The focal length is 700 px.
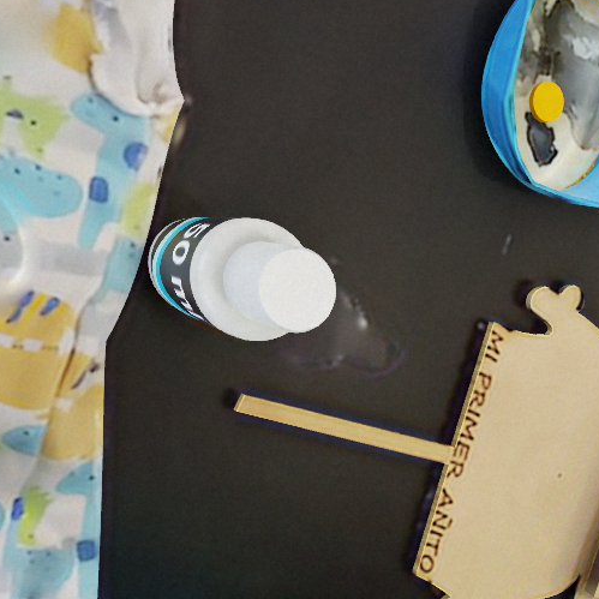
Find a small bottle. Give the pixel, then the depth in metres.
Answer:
[196,273], 0.185 metres

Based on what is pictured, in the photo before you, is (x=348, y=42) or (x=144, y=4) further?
(x=348, y=42)

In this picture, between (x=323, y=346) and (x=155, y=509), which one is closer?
(x=155, y=509)

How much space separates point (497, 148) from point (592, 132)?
2.29 inches

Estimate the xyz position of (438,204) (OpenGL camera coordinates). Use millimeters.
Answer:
(56, 38, -283)

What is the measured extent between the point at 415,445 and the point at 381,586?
0.061m

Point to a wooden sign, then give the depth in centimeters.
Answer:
(540, 473), 31.6 centimeters

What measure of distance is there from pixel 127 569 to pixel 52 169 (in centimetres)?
13.8

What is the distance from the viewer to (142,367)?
0.240m

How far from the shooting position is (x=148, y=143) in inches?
8.96

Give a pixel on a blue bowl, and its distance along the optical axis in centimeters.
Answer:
(573, 35), 29.8 centimeters

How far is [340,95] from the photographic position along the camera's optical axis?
260mm

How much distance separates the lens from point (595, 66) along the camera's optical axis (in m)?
0.305

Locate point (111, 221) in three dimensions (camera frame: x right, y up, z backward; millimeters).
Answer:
(-61, 25, -228)

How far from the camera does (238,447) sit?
25.8cm

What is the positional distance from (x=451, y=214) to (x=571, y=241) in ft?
0.219

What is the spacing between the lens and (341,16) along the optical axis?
0.256 m

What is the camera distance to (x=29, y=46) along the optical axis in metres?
0.210

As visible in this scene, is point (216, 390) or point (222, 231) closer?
point (222, 231)

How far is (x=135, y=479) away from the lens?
243mm
